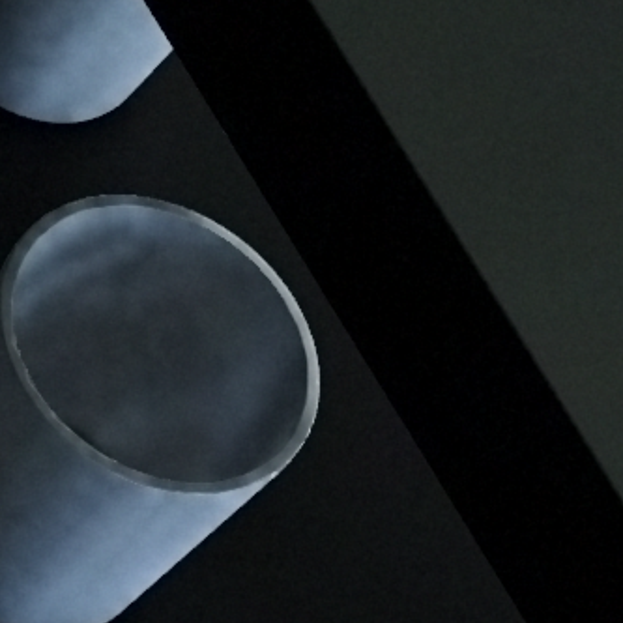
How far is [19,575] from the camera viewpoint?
1.48 m

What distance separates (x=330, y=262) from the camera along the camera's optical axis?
4.099 feet

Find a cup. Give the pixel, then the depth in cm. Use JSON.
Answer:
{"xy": [94, 386], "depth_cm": 153.3}

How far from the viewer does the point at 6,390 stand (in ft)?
4.72

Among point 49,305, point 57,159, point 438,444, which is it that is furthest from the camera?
point 57,159

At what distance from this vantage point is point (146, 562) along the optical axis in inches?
58.03

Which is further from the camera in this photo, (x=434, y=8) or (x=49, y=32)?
(x=49, y=32)

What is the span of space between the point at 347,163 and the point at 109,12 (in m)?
0.33

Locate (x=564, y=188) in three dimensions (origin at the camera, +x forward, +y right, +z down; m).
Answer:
(1.234, 0.055, -0.027)

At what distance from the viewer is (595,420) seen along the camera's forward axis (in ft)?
3.95

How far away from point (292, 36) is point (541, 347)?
12.2 cm

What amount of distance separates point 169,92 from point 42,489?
216mm

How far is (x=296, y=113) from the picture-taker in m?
1.24

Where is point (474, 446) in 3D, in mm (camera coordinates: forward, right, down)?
(1227, 35, 29)

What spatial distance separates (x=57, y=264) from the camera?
1487 mm

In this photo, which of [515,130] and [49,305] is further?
[49,305]

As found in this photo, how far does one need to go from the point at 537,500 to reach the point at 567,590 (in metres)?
0.04

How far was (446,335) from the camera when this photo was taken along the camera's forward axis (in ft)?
4.02
